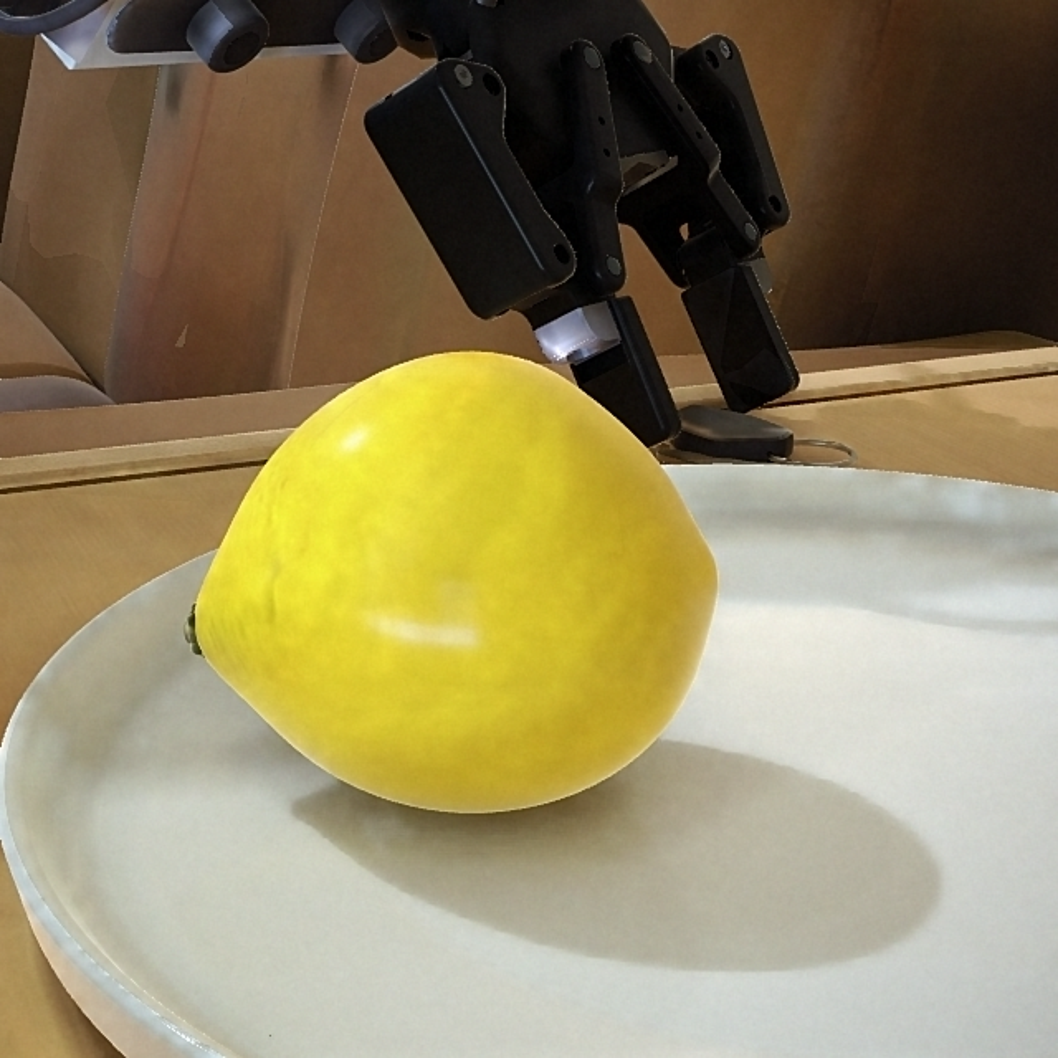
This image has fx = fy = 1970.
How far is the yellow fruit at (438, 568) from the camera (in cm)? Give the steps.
True size ≈ 7.2 cm
Endpoints: (290, 436), (643, 750)
Size in the image = √((643 - 290)² + (750 - 436)²) = 472 px
Distance from the camera = focal length × true size / size in the image = 1970 × 7.2 / 472 = 30.1 cm
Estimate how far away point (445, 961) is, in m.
0.274
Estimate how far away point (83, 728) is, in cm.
33.0
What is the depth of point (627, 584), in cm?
28.9
